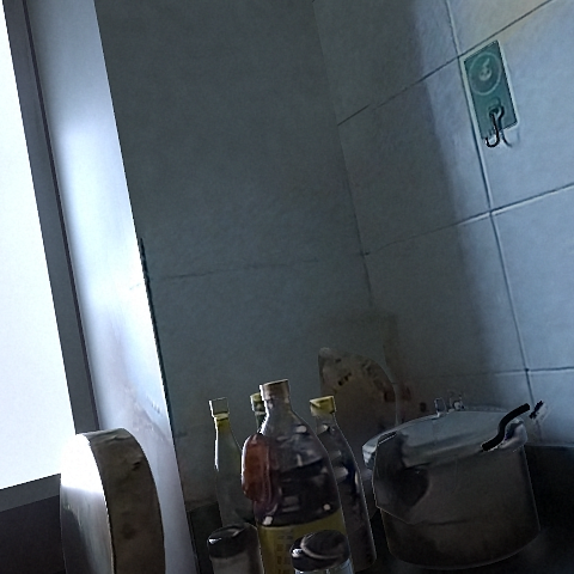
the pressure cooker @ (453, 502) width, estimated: 23 cm.
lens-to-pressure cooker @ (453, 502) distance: 88 cm.
